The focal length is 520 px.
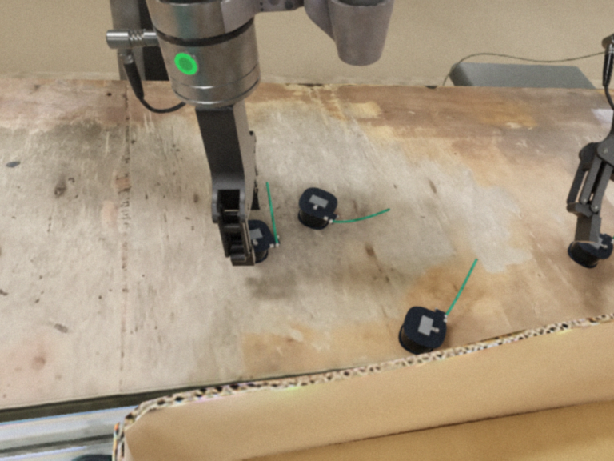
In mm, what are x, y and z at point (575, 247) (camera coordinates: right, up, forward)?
(270, -17, 524)

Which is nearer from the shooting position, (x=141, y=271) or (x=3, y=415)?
(x=3, y=415)

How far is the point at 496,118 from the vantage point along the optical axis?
657mm

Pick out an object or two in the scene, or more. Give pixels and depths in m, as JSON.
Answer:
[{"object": "black component", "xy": [261, 230], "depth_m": 0.456}]

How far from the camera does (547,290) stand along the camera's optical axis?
0.50 meters

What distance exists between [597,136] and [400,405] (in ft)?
1.75

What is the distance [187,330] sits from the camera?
0.41 m

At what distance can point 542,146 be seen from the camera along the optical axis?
63.7cm

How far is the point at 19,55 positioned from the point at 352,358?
6.001 ft

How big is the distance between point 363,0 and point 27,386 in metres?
0.34

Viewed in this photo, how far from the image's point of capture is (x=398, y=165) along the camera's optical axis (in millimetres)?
573

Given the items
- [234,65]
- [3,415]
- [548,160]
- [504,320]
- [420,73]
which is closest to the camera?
[234,65]

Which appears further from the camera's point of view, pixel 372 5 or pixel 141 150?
pixel 141 150

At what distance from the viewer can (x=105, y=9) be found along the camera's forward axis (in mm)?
2018

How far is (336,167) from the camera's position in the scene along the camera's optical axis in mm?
554

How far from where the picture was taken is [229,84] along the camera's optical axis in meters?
0.30

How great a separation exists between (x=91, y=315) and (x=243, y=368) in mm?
127

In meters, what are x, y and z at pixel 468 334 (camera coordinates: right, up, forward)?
(0.140, -0.091, 0.452)
